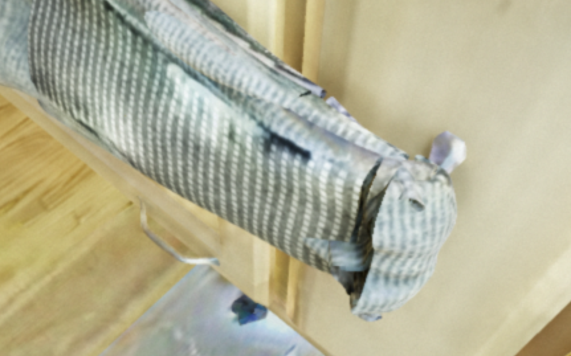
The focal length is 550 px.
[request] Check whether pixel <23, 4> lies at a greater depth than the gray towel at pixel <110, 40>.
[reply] Yes
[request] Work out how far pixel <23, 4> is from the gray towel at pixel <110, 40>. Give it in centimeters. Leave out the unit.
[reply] 9.7
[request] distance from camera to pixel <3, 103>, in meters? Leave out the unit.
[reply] 0.995
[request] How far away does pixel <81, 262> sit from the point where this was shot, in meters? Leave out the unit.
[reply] 1.443
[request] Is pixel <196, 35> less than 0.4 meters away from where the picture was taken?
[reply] Yes
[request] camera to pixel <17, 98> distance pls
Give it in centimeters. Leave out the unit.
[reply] 59.8
